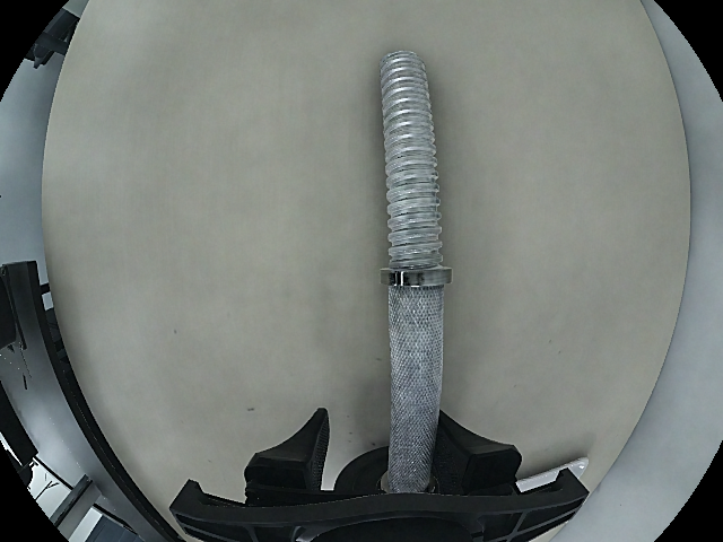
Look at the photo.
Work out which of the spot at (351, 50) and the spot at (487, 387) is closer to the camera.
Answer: the spot at (351, 50)
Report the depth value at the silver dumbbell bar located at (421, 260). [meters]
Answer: approx. 0.11 metres
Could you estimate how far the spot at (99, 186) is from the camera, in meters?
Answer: approx. 0.13 metres
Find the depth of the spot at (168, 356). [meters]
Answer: approx. 0.16 metres
